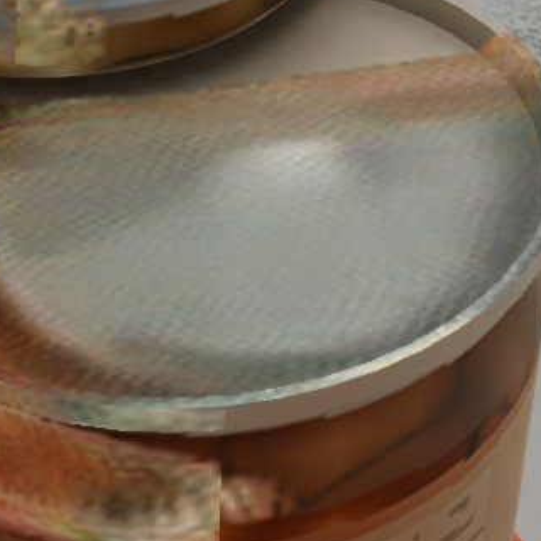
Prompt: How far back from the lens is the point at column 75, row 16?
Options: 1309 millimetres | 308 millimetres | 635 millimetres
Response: 308 millimetres

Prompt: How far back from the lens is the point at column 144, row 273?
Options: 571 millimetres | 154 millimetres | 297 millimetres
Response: 297 millimetres

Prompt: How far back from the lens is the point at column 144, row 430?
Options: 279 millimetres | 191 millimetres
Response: 279 millimetres

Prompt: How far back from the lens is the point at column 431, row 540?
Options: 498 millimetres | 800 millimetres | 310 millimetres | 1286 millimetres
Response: 310 millimetres

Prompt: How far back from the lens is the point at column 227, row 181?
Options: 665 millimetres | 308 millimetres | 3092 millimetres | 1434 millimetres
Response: 308 millimetres

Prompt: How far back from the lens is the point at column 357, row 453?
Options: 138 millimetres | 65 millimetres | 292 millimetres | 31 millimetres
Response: 292 millimetres

